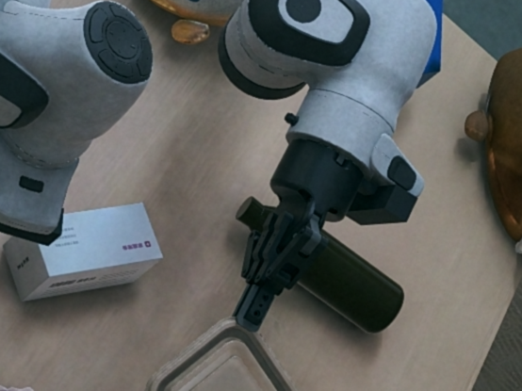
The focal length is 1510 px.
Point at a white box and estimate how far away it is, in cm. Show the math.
Pixel: (102, 251)
Edges: (8, 263), (155, 238)
Apparent size = sqrt((155 - 8)**2 + (263 - 238)**2) = 149 px
Real size ~ 14.4 cm
Distance = focal length * real size / apparent size = 1510 * 14.4 / 149 = 145.9 cm
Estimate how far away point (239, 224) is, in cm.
161.6
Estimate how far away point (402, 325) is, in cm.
166.5
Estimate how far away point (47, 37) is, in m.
1.14
